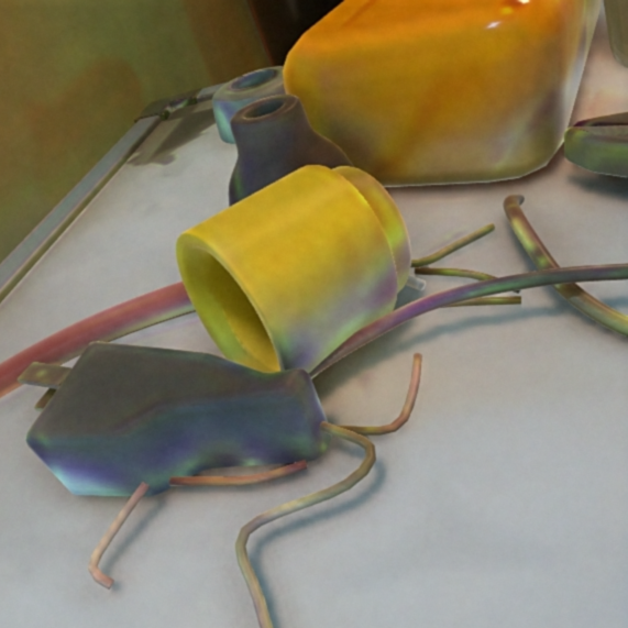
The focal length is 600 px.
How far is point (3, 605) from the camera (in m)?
0.10
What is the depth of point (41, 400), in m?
0.13
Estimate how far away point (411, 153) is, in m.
0.15
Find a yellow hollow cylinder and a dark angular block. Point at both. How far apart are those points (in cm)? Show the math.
Yellow hollow cylinder: pixel (314, 239), depth ≈ 9.9 cm
Dark angular block: pixel (183, 421), depth ≈ 10.0 cm
Offset across the image ≈ 3.7 cm
Depth offset = 10.0 - 9.9 = 0.1 cm
Straight-line distance = √(offset across the image² + depth offset²) = √(3.7² + 0.1²) = 3.7 cm
